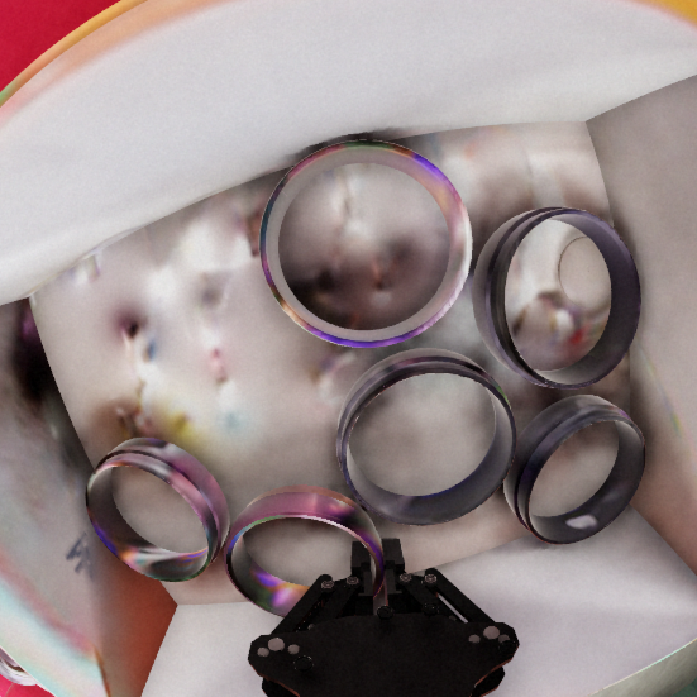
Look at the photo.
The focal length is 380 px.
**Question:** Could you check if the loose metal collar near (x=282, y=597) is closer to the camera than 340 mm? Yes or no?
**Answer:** yes

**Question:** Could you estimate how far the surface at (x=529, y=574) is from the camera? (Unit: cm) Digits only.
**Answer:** 14.6

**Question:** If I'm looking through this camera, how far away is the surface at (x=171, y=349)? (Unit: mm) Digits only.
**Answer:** 150

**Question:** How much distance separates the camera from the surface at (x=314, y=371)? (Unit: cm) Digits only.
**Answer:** 15.1

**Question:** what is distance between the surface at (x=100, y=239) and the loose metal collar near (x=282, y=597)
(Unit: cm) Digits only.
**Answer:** 18.5

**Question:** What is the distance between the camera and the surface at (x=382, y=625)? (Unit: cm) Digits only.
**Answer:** 10.3

